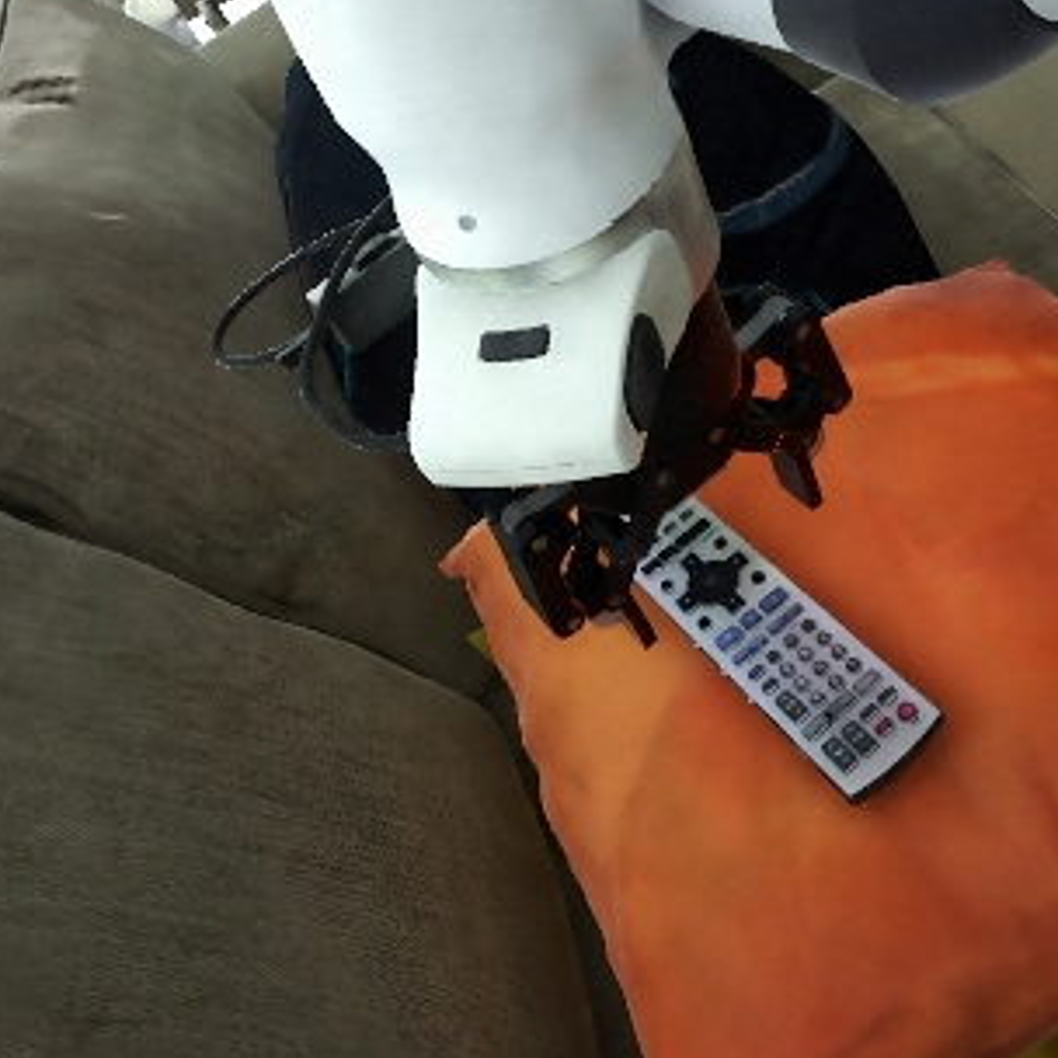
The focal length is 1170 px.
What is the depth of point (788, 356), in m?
0.43
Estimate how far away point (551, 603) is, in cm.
42.4
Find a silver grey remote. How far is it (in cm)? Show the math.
Location: (816, 683)
Opposite edges: (739, 688), (821, 607)
Apparent span = sqrt((821 - 739)**2 + (688 - 607)**2) = 115 px
Actual span ~ 5.0 cm
Distance = focal length * actual span / apparent span = 1170 * 5.0 / 115 = 50.9 cm
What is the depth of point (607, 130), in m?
0.30
